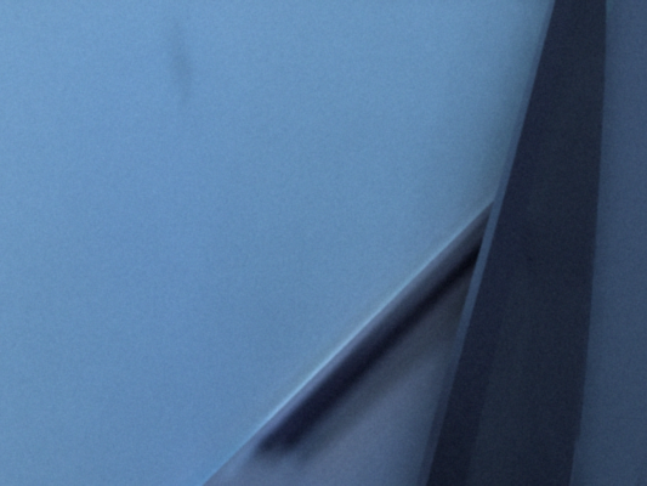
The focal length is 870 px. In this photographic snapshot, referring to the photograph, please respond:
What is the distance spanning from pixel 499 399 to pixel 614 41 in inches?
2.48

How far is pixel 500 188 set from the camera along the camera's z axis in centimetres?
14.2

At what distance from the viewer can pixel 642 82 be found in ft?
0.488

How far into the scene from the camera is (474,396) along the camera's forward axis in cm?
13.6

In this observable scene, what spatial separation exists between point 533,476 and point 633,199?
1.91 inches

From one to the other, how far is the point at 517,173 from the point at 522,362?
30mm

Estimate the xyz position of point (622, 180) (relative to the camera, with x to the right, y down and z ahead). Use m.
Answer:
(0.050, -0.010, 0.147)

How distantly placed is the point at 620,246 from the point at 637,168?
13 mm

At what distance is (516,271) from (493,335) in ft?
0.035

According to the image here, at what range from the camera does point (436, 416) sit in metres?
0.139

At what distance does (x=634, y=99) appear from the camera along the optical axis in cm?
14.8

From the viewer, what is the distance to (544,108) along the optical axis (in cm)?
14.1

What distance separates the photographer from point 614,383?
0.145 meters

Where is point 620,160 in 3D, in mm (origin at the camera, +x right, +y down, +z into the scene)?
(50, -14, 147)

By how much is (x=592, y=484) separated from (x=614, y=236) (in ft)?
0.133

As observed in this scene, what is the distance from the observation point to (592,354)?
14.5 centimetres

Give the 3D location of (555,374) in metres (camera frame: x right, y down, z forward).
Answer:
(0.037, 0.021, 0.141)

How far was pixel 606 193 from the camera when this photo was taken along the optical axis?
0.147 meters
